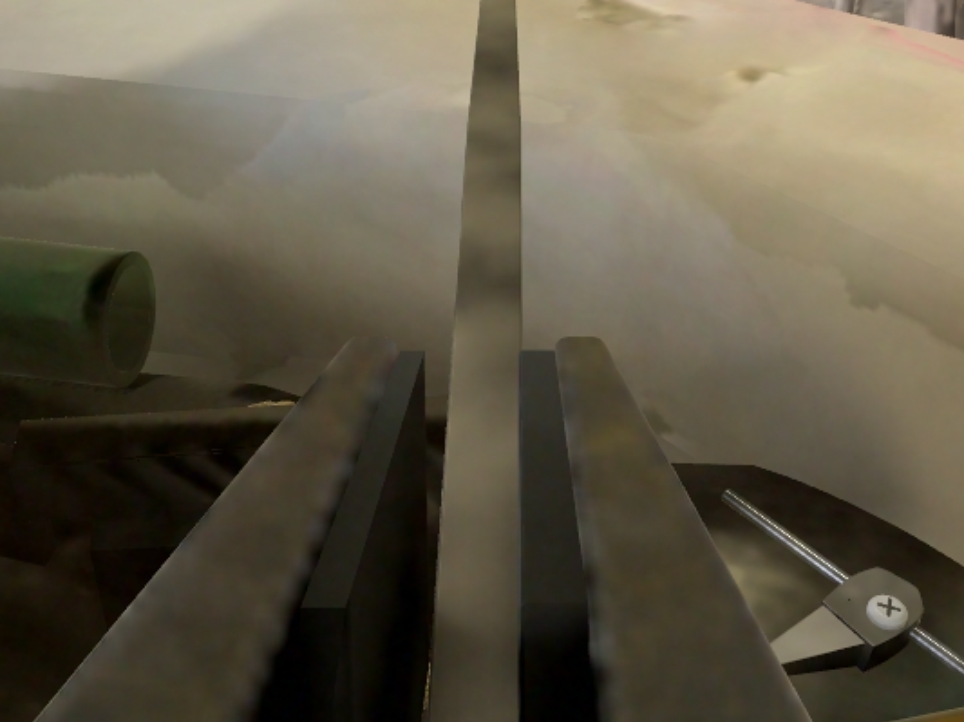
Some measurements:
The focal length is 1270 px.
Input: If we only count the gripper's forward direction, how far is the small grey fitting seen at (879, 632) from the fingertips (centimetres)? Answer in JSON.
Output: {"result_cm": 14.3}
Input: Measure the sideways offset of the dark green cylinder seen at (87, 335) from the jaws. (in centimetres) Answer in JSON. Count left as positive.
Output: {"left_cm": 10.2}
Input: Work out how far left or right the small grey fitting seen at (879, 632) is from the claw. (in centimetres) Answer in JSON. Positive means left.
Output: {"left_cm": -8.0}
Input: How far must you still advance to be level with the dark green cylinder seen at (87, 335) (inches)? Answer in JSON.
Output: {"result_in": 8.0}
